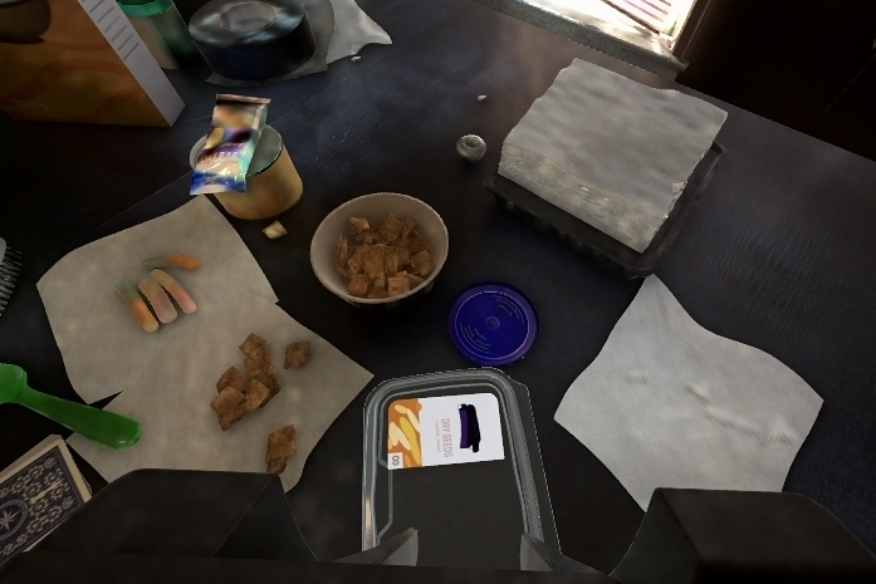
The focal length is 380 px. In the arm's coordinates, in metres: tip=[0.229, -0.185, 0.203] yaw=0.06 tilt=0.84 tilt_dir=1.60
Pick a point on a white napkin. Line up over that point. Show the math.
White napkin: pixel (724, 418)
Where the gripper would land: (463, 527)
Error right in the picture ≈ 0.211 m
Error up in the picture ≈ 0.083 m
Picture right, in the arm's axes = (cos(yaw), sin(yaw)) = (cos(0.06), sin(0.06)) = (0.998, 0.060)
Picture up, in the arm's axes = (-sin(yaw), cos(yaw)) = (-0.060, 0.998)
Move = error right × picture right + error up × picture up = 0.211 × (0.998, 0.060) + 0.083 × (-0.060, 0.998) = (0.206, 0.095) m
New position = tip + move = (0.229, -0.185) + (0.206, 0.095) = (0.435, -0.090) m
Length of the move = √(0.206² + 0.095²) = 0.227 m
Lined up already (within 0.02 m)? 0.227 ≥ 0.02, so no
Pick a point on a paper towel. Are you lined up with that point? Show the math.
Paper towel: pixel (121, 356)
Where the gripper would land: (463, 527)
Error right in the picture ≈ -0.297 m
Error up in the picture ≈ 0.113 m
Picture right, in the arm's axes = (cos(yaw), sin(yaw)) = (cos(0.06), sin(0.06)) = (0.998, 0.060)
Picture up, in the arm's axes = (-sin(yaw), cos(yaw)) = (-0.060, 0.998)
Move = error right × picture right + error up × picture up = -0.297 × (0.998, 0.060) + 0.113 × (-0.060, 0.998) = (-0.303, 0.095) m
New position = tip + move = (0.229, -0.185) + (-0.303, 0.095) = (-0.074, -0.090) m
Length of the move = √((-0.303)² + 0.095²) = 0.318 m
Lined up (within 0.02 m)? 0.318 ≥ 0.02, so no
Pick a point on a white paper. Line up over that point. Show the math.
White paper: pixel (316, 381)
Where the gripper would land: (463, 527)
Error right in the picture ≈ -0.129 m
Error up in the picture ≈ 0.099 m
Picture right, in the arm's axes = (cos(yaw), sin(yaw)) = (cos(0.06), sin(0.06)) = (0.998, 0.060)
Picture up, in the arm's axes = (-sin(yaw), cos(yaw)) = (-0.060, 0.998)
Move = error right × picture right + error up × picture up = -0.129 × (0.998, 0.060) + 0.099 × (-0.060, 0.998) = (-0.135, 0.091) m
New position = tip + move = (0.229, -0.185) + (-0.135, 0.091) = (0.094, -0.094) m
Length of the move = √((-0.135)² + 0.091²) = 0.163 m
Lined up already (within 0.02 m)? 0.163 ≥ 0.02, so no
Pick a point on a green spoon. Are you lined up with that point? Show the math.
Green spoon: pixel (13, 386)
Where the gripper would land: (463, 527)
Error right in the picture ≈ -0.369 m
Error up in the picture ≈ 0.084 m
Picture right, in the arm's axes = (cos(yaw), sin(yaw)) = (cos(0.06), sin(0.06)) = (0.998, 0.060)
Picture up, in the arm's axes = (-sin(yaw), cos(yaw)) = (-0.060, 0.998)
Move = error right × picture right + error up × picture up = -0.369 × (0.998, 0.060) + 0.084 × (-0.060, 0.998) = (-0.373, 0.062) m
New position = tip + move = (0.229, -0.185) + (-0.373, 0.062) = (-0.144, -0.123) m
Length of the move = √((-0.373)² + 0.062²) = 0.378 m
Lined up (within 0.02 m)? 0.378 ≥ 0.02, so no
